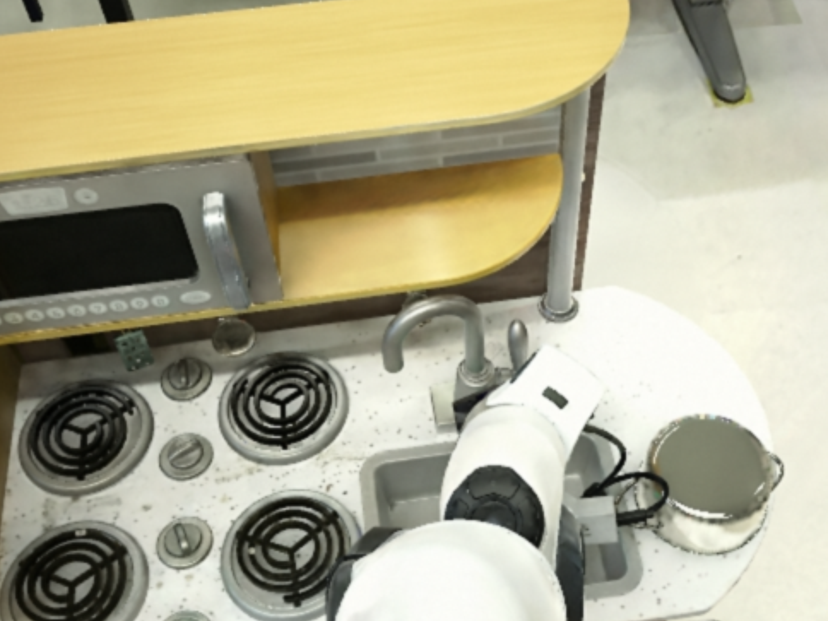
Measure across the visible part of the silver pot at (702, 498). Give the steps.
True size ≈ 13.4 cm
Edges: (676, 549), (735, 421)
Apparent size = √((735 - 676)² + (549 - 421)²) = 141 px
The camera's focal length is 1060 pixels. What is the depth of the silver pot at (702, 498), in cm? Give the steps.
Depth = focal length × true size / apparent size = 1060 × 13.4 / 141 = 100.7 cm
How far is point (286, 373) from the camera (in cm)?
111.2
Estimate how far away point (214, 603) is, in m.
0.979
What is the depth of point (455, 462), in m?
0.734
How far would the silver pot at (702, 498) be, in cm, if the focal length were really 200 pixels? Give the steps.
Depth = focal length × true size / apparent size = 200 × 13.4 / 141 = 19.0 cm
